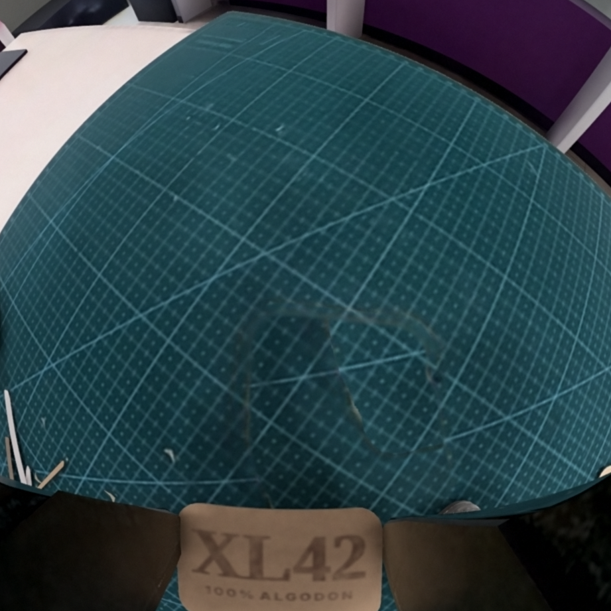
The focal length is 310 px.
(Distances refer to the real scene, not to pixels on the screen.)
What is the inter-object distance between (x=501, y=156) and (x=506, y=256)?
0.059 metres

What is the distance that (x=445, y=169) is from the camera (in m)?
0.127

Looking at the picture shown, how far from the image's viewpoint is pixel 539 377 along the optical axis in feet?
0.345

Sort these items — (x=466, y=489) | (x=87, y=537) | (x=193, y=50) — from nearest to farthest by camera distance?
(x=87, y=537)
(x=466, y=489)
(x=193, y=50)

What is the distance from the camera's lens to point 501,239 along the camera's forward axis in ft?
0.390

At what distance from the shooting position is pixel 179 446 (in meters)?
0.105

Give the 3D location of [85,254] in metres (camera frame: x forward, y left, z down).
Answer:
(0.125, 0.106, -0.024)

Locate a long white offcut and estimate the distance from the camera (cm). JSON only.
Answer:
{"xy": [15, 441], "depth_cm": 10.2}

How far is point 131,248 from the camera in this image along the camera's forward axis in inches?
4.87

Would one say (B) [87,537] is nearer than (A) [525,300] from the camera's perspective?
Yes

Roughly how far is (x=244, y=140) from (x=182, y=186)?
3.7 cm

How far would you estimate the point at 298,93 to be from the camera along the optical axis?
0.462 feet

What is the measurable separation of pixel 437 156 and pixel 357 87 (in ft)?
0.199

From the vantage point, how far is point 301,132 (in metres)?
0.134

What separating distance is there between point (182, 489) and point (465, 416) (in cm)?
11.2

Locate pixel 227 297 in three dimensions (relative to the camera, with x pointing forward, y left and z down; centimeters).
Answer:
(11.7, 3.0, -0.3)

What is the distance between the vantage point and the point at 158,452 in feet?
0.342

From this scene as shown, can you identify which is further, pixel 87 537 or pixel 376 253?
pixel 376 253
